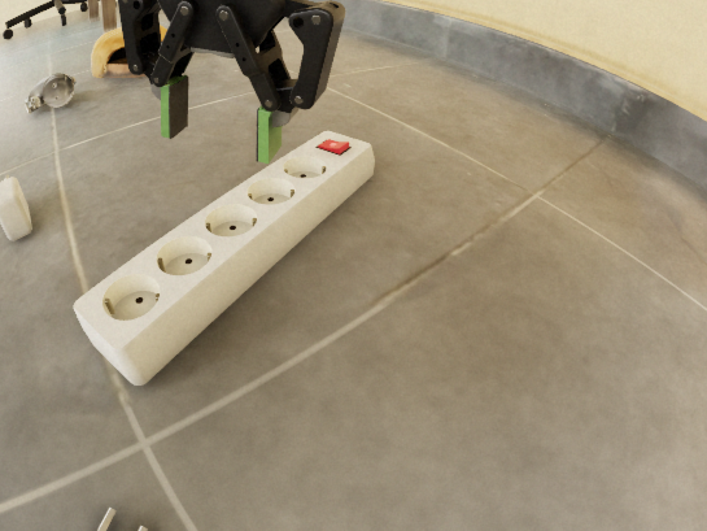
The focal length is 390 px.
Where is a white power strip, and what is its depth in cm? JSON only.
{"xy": [186, 284], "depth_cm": 21.1}
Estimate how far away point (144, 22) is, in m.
0.217
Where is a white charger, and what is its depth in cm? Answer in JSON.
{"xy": [16, 223], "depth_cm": 26.1}
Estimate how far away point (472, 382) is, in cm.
21.1
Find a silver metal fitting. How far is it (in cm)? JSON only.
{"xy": [56, 90], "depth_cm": 49.8}
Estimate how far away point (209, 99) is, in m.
0.530
